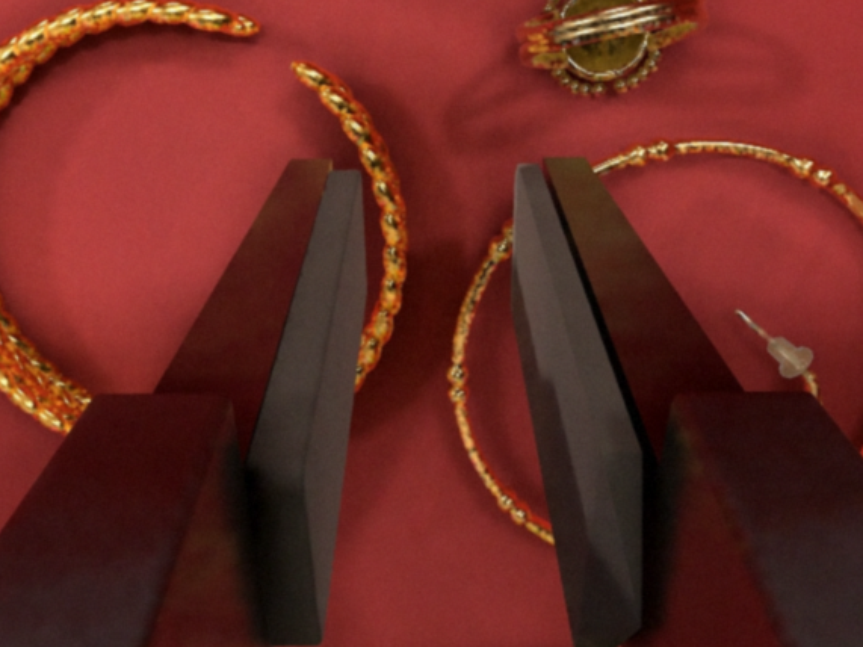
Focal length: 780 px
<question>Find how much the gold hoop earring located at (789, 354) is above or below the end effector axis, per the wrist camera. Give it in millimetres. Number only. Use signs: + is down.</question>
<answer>+23</answer>
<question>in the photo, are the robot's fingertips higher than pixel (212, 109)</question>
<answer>no</answer>
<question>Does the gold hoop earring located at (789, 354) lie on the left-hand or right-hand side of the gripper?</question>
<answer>right</answer>
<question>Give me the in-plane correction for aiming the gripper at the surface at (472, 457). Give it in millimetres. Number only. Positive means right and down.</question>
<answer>[+5, +37]</answer>
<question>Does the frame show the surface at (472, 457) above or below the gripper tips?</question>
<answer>below</answer>
